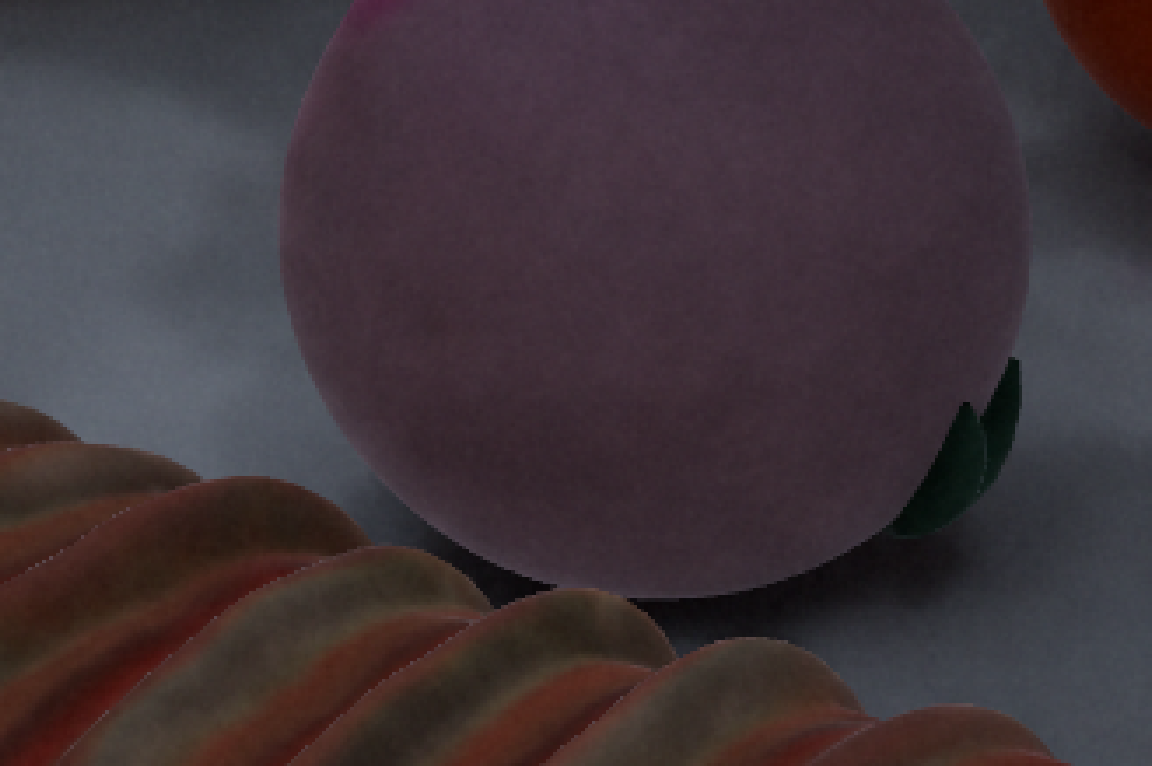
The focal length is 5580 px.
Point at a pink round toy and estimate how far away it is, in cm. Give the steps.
Location: (751, 183)
Opposite edges: (276, 230), (1032, 230)
Size in the image = 1032 - 276 = 756 px
Physical size ≈ 6.5 cm
Distance = focal length × physical size / size in the image = 5580 × 6.5 / 756 = 48.0 cm
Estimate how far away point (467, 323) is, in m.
0.465
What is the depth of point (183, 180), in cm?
58.4
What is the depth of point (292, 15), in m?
0.631
